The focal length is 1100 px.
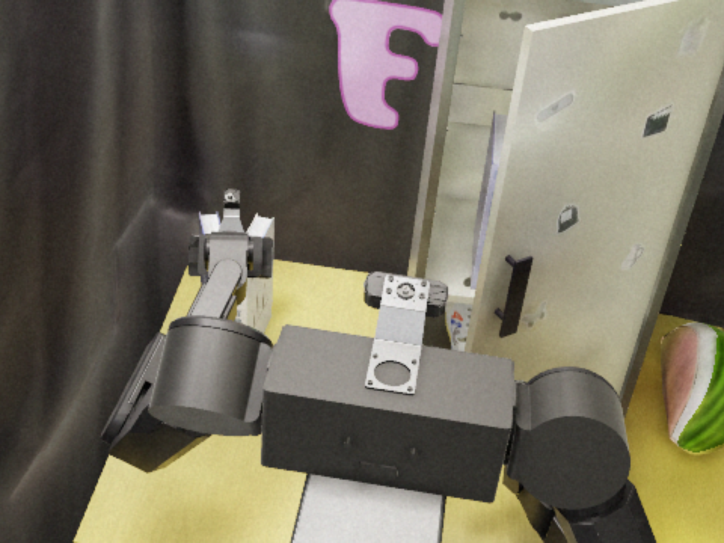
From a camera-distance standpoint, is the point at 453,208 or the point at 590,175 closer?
the point at 590,175

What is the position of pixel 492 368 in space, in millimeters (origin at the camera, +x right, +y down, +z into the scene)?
(142, 106, 1191)

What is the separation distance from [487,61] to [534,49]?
57.7cm

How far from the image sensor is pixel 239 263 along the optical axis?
165.7 cm

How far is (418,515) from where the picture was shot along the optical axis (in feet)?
3.844

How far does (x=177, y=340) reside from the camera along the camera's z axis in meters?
1.194

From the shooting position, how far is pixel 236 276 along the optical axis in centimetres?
163.3

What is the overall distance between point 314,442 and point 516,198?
465 millimetres

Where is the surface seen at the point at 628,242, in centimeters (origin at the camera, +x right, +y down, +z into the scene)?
(40.0, -4.4, 164.6)

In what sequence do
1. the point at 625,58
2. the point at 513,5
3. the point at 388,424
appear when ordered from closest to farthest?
the point at 388,424 < the point at 625,58 < the point at 513,5

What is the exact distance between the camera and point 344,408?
113.6 centimetres

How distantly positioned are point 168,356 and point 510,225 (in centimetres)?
51.9

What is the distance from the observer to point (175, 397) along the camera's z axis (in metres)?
1.162

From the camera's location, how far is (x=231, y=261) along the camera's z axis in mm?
1643

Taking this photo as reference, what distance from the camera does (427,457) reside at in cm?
116.3

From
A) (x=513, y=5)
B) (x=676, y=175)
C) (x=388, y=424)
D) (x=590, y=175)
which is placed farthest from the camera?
(x=513, y=5)

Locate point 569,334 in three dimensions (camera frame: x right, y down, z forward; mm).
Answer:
(323, 98, 1709)

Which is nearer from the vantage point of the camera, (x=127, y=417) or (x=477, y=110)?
(x=127, y=417)

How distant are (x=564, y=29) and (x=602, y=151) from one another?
0.233 meters

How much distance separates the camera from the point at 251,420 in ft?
3.857

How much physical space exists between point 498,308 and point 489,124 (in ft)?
1.603

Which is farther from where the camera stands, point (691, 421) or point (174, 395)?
point (691, 421)

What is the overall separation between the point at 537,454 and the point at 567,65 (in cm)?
48.9
